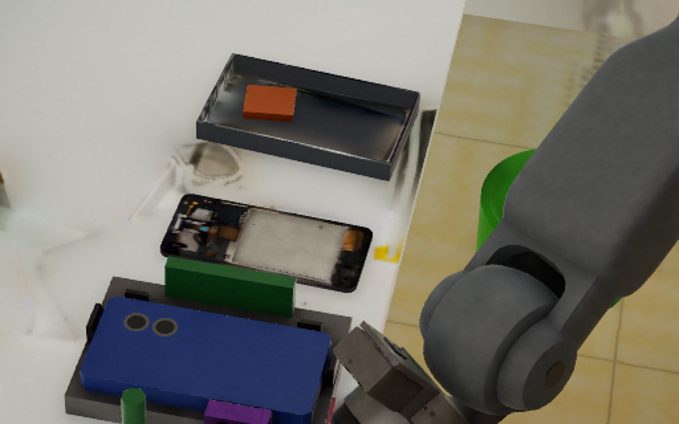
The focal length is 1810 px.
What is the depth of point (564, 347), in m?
1.153
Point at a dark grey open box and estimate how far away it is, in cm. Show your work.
Location: (356, 117)
Edge pixels: (211, 93), (408, 137)
Size in the image = √((408 − 211)² + (137 − 93)²) = 202 px
Actual size ≈ 18.1 cm
Distance from the camera = focal length × actual size / size in the image = 1810 × 18.1 / 202 = 162.2 cm
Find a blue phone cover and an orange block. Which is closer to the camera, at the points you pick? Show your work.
Blue phone cover: at (135, 338), depth ≈ 134.0 cm
Orange block: at (264, 98), depth ≈ 159.6 cm
Depths: 134.0 < 159.6
Closer to the camera: blue phone cover
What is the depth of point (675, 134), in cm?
115.4
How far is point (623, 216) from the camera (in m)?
1.146
